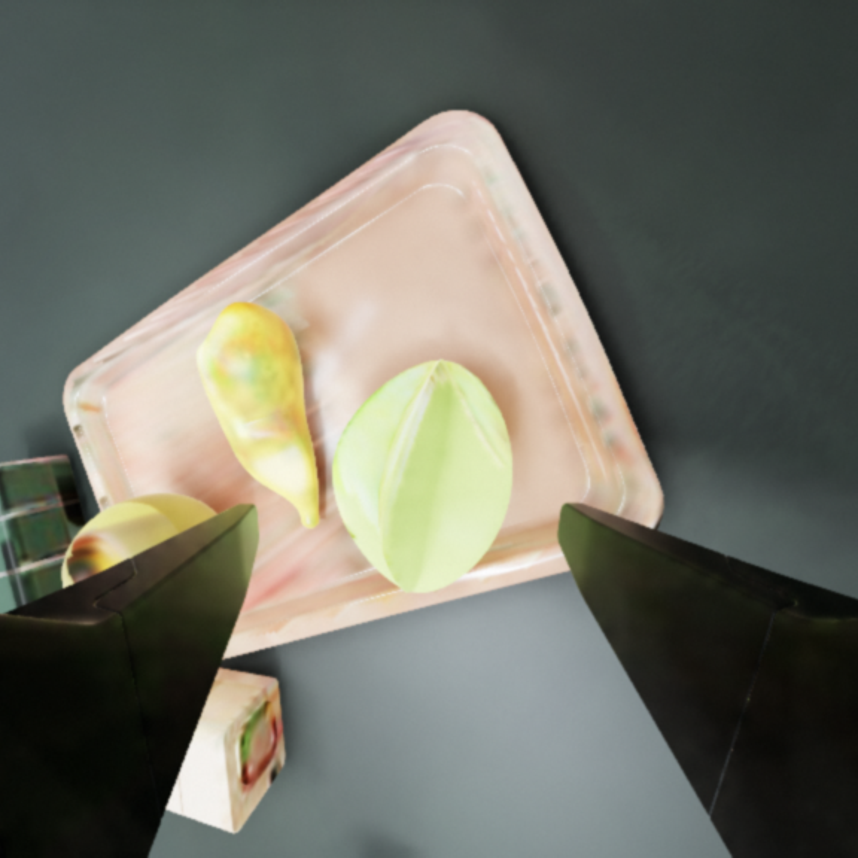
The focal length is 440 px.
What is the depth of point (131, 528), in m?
0.149
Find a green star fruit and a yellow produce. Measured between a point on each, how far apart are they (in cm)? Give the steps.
Green star fruit: at (423, 469), depth ≈ 12.1 cm
Yellow produce: at (236, 377), depth ≈ 14.7 cm
Offset in the image plane ≈ 6.5 cm
Depth offset = 14.7 − 12.1 = 2.6 cm
Distance = √(offset in the image plane² + depth offset²) = √(6.5² + 2.6²) = 7.0 cm
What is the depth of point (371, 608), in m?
0.163
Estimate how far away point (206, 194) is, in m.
0.188
